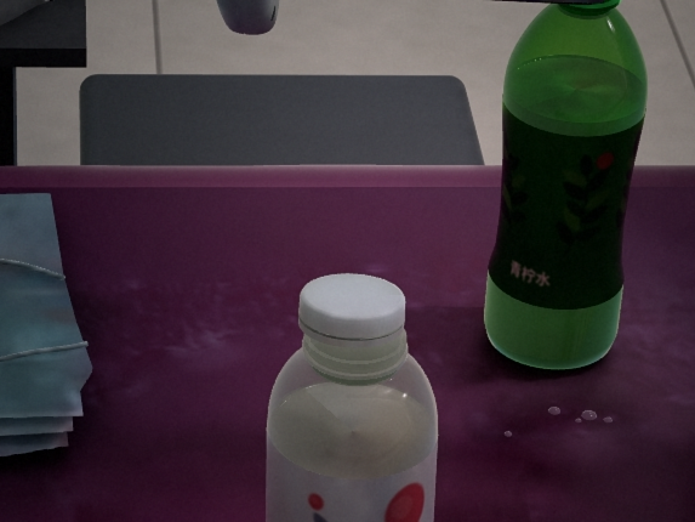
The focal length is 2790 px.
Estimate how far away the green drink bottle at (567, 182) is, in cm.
127.6
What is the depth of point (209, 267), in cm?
137.1
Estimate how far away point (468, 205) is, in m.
1.434
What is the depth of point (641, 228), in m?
1.425
